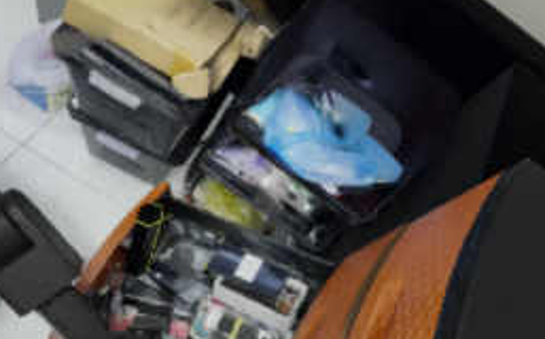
[request] Work out whether the point at (189, 56) or the point at (211, 299) is the more distant one.
[reply] the point at (211, 299)
[request] How far back from the lens is the black storage bin seen at (98, 60)? A rough figure will do.
[reply] 91 centimeters
[request] What depth does the camera see the point at (317, 272) at? A rough figure will do.
[reply] 102 centimeters
